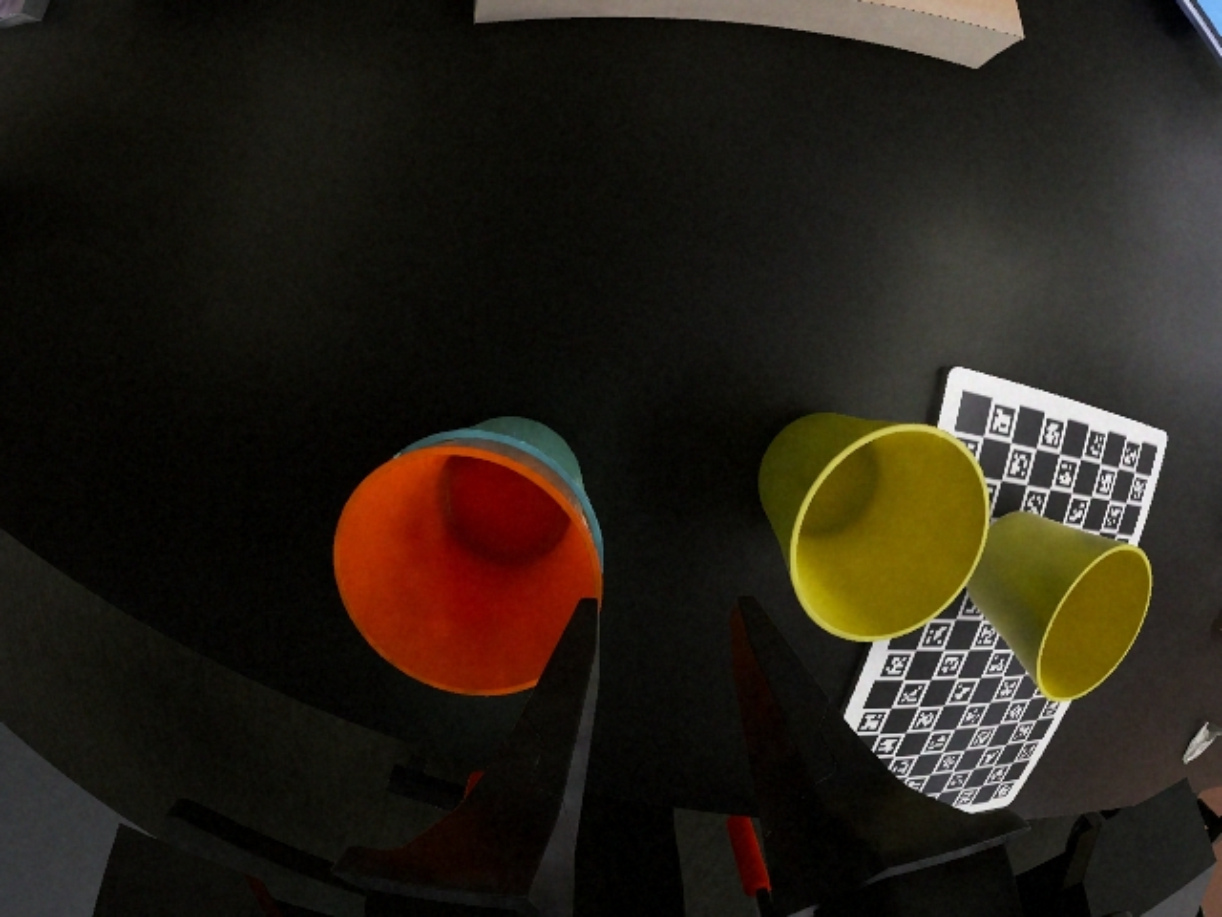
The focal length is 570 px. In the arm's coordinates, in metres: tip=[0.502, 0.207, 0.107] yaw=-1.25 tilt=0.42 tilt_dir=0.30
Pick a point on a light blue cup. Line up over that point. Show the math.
Light blue cup: pixel (575, 484)
Spot straight below the gripper: (637, 469)
Offset right in the picture ≈ -0.023 m
Offset up in the picture ≈ 0.017 m (measured in the arm's xy plane; from this camera angle, the point appears below the landing spot)
Picture right, in the arm's axes = (cos(yaw), sin(yaw)) = (cos(-1.25), sin(-1.25)) = (0.315, -0.949)
Picture up, in the arm's axes = (-sin(yaw), cos(yaw)) = (0.949, 0.315)
Move = offset right * picture right + offset up * picture up = -0.023 * (0.315, -0.949) + 0.017 * (0.949, 0.315) = (0.009, 0.027) m
Target = tip + move = (0.502, 0.207) + (0.009, 0.027) = (0.511, 0.234) m
Length of the move = sqrt(0.009^2 + 0.027^2) = 0.028 m
Lined up to begin with (within 0.02 m)? 0.028 >= 0.02, so no
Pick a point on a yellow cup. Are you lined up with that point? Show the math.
Yellow cup: pixel (875, 564)
Spot straight below the gripper: (637, 469)
Offset right in the picture ≈ 0.098 m
Offset up in the picture ≈ -0.031 m
Picture right, in the arm's axes = (cos(yaw), sin(yaw)) = (cos(-1.25), sin(-1.25)) = (0.315, -0.949)
Picture up, in the arm's axes = (-sin(yaw), cos(yaw)) = (0.949, 0.315)
Move = offset right * picture right + offset up * picture up = 0.098 * (0.315, -0.949) + (-0.031) * (0.949, 0.315) = (0.001, -0.103) m
Target = tip + move = (0.502, 0.207) + (0.001, -0.103) = (0.503, 0.104) m
Length of the move = sqrt(0.001^2 + (-0.103)^2) = 0.103 m
Lined up (within 0.02 m)? 0.103 >= 0.02, so no
